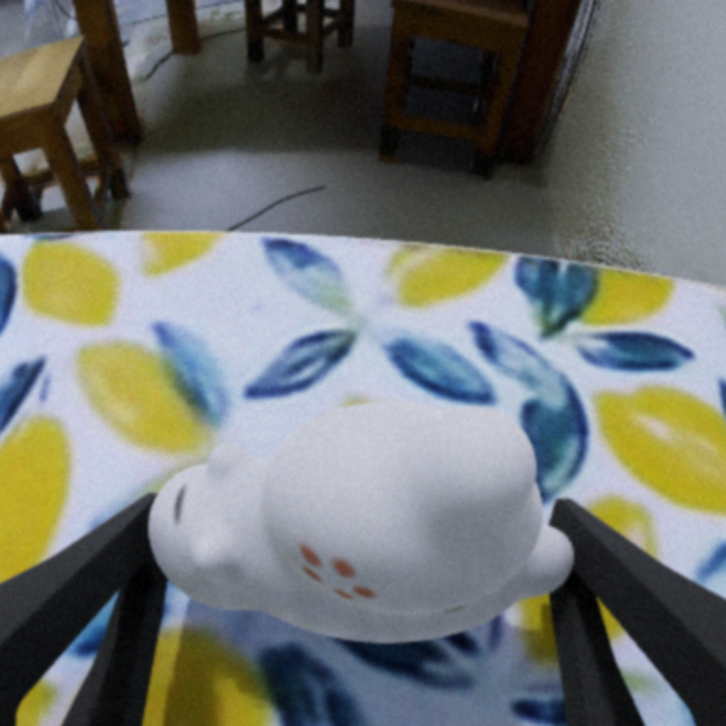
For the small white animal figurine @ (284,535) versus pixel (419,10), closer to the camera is the small white animal figurine @ (284,535).
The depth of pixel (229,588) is 3 inches.
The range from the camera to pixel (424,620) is 3 inches.
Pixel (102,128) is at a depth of 44 inches.
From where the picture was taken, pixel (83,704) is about 3 inches away.
